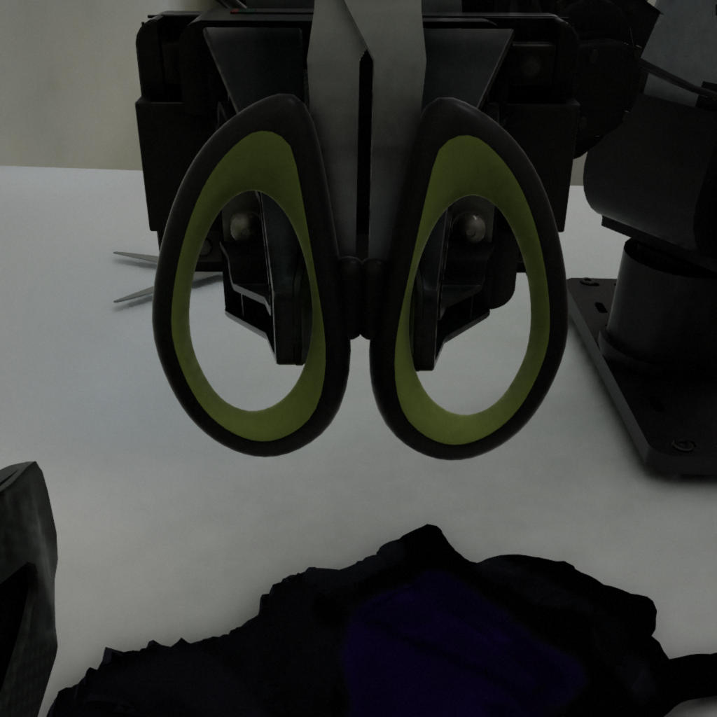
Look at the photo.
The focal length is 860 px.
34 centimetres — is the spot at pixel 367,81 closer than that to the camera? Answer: yep
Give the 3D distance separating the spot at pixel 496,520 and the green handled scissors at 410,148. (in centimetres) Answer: They're about 26.9 centimetres apart.
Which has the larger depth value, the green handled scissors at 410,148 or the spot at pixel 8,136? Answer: Farther: the spot at pixel 8,136
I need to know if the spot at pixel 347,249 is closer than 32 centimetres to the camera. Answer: yep
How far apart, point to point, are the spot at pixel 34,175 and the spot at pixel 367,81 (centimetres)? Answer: Roughly 64.7 centimetres.
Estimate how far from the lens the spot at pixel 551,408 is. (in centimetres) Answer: Roughly 45.4 centimetres from the viewpoint.
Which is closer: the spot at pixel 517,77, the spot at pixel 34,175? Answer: The spot at pixel 517,77 is the nearer one.
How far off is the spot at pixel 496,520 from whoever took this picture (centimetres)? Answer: It's roughly 37.3 centimetres from the lens.
